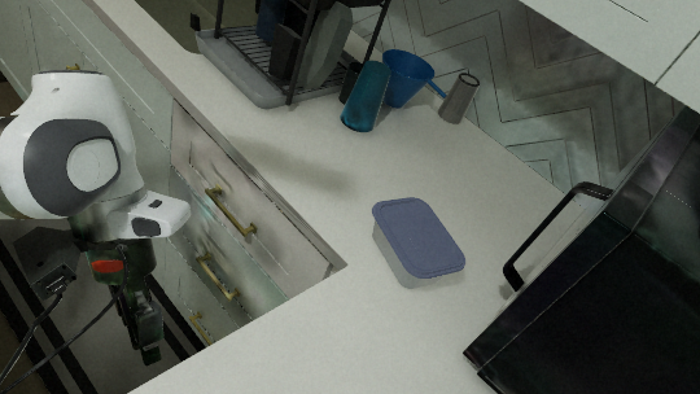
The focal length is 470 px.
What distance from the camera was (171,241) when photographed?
4.331 feet

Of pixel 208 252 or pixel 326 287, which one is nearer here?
pixel 326 287

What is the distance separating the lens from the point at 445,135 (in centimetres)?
118.0

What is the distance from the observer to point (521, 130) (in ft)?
3.89

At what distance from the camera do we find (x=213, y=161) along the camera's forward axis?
39.86 inches

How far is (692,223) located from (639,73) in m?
0.26

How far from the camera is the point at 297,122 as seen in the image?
102.5 cm

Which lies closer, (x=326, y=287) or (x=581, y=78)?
(x=326, y=287)

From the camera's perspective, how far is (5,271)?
151.2 centimetres

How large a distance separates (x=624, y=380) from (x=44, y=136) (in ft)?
2.13

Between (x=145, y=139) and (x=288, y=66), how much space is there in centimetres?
45.3

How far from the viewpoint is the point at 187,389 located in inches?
21.51

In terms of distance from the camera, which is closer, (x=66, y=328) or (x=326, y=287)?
(x=326, y=287)

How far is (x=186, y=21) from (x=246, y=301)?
109.9 cm

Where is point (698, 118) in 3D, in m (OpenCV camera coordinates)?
(0.550, -0.119, 0.783)

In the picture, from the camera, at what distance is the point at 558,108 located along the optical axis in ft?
3.65

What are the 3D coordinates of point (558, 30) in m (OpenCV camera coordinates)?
(0.444, -0.351, 1.070)
